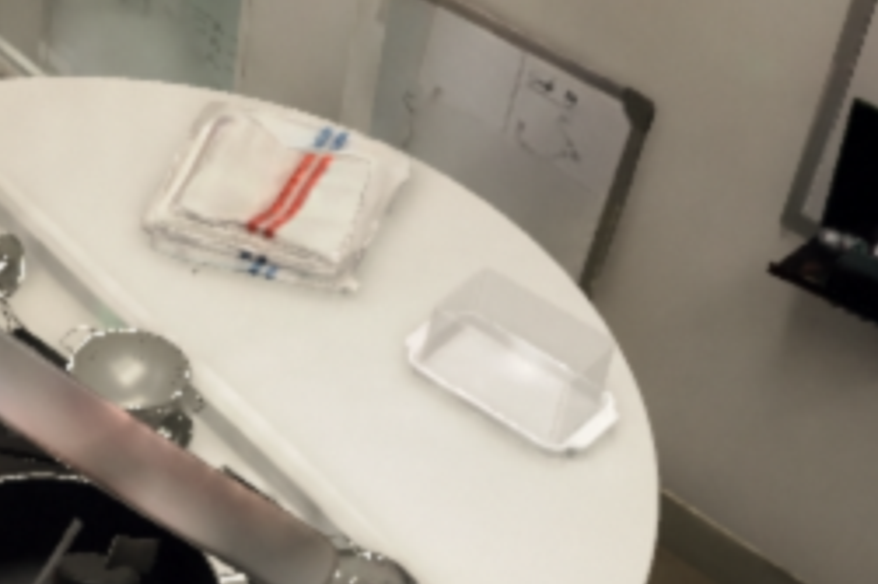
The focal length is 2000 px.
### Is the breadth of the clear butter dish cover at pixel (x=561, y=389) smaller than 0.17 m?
yes

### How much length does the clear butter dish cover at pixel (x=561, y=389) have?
0.16 m

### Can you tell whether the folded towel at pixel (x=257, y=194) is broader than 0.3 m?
no

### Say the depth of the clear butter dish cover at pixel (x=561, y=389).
1.57 m

